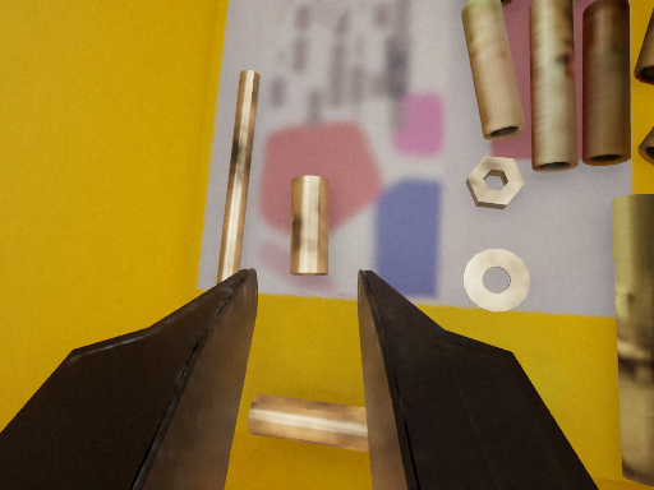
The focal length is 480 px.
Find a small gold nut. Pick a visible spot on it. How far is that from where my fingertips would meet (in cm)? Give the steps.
Where the fingertips would meet: at (307, 282), depth ≈ 8.0 cm
Small gold nut: at (491, 200), depth ≈ 9.7 cm
Forward = object depth - fingertip depth = 9.7 - 8.0 = 1.7 cm
Right of the fingertips ≈ 3.7 cm
Down from the fingertips ≈ -1.5 cm
Total distance = √(forward² + right² + down²) = √(1.7² + 3.7² + (-1.5)²) = 4.3 cm
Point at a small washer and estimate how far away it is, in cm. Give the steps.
Pixel: (478, 296)
Edge pixels: (463, 280), (530, 280)
Apparent size = 530 - 463 = 67 px
Physical size ≈ 1.3 cm
Depth = focal length · physical size / apparent size = 480 · 1.3 / 67 = 9.3 cm
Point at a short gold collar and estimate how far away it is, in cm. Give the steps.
Pixel: (308, 243)
Edge pixels: (309, 176), (309, 275)
Apparent size = 275 - 176 = 99 px
Physical size ≈ 2.1 cm
Depth = focal length · physical size / apparent size = 480 · 2.1 / 99 = 10.2 cm
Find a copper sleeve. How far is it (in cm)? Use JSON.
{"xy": [276, 419], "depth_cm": 9.6}
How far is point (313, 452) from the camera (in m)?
0.099
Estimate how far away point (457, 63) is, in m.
0.108
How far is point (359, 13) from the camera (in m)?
0.114
